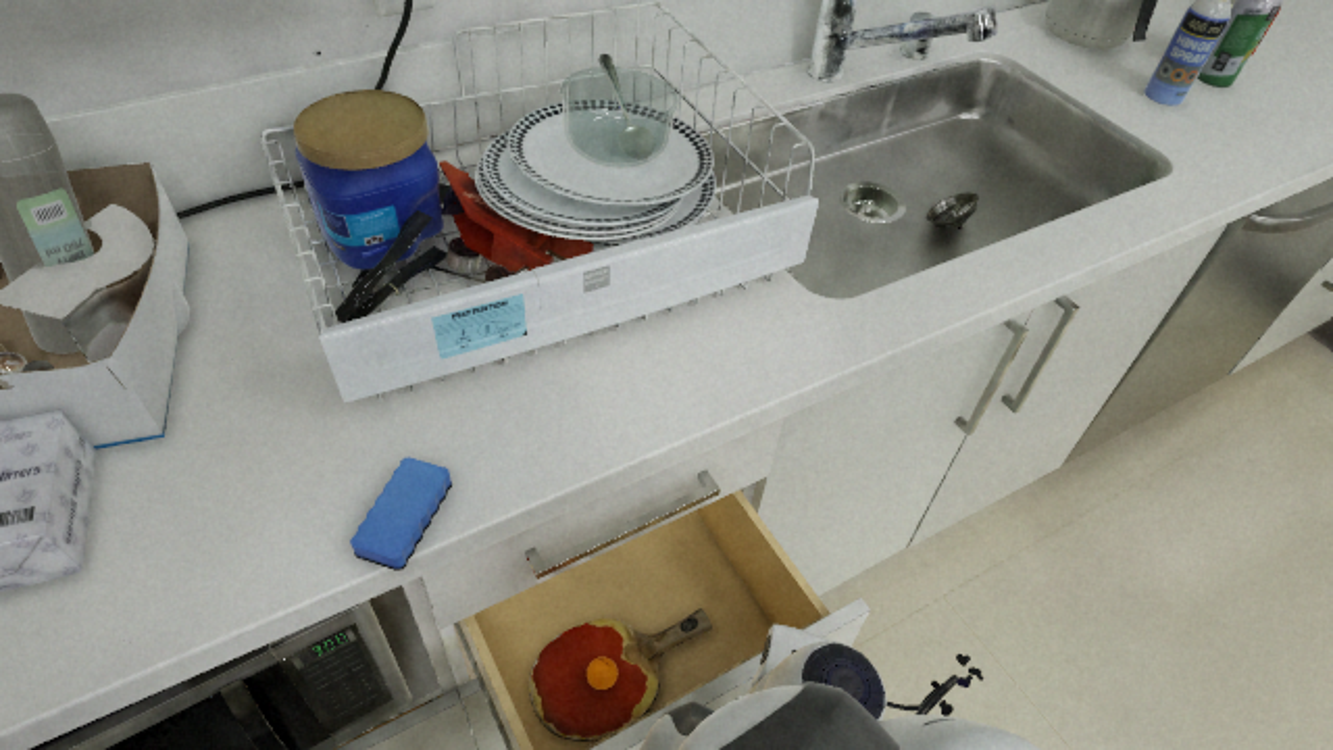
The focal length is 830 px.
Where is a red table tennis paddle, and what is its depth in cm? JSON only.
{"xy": [575, 707], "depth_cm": 105.6}
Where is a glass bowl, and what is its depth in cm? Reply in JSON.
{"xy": [640, 136], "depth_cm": 101.0}
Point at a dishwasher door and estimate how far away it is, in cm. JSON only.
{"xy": [1296, 244], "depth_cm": 158.1}
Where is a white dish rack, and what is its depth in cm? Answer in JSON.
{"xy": [384, 361], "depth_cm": 83.6}
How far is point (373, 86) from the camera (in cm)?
109.9
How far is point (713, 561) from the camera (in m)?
1.217
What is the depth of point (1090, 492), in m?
1.933
